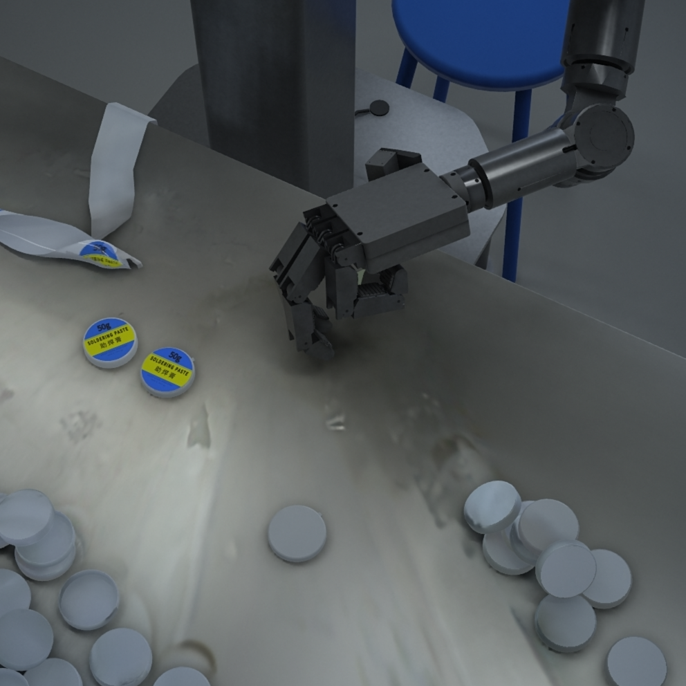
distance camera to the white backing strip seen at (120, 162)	4.6 ft
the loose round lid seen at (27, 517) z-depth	3.8 ft
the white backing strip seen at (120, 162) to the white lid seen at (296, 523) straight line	1.5 ft
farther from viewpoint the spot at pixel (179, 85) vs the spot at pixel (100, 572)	The spot at pixel (179, 85)
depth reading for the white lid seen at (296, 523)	3.9 ft
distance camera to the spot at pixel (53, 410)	4.1 ft
